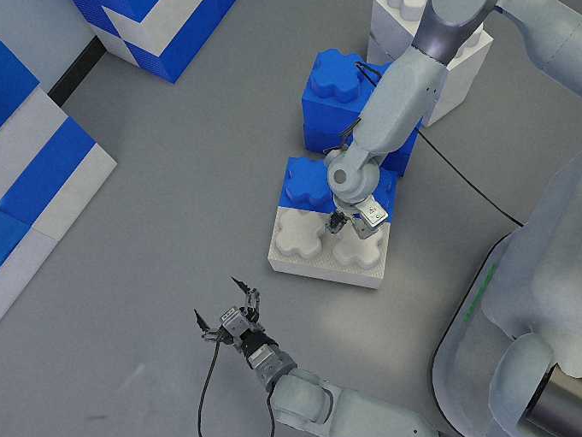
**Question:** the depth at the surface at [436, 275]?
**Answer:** It's about 1.35 meters away.

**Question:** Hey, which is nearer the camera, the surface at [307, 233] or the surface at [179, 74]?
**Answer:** Going with the surface at [307, 233].

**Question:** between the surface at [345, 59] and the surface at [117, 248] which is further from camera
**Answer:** It's the surface at [117, 248].

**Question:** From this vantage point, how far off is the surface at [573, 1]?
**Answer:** It's about 1.60 meters away.

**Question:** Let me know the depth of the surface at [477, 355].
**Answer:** Approximately 1.04 meters.

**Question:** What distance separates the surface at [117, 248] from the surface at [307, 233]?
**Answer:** Looks like 0.63 meters.

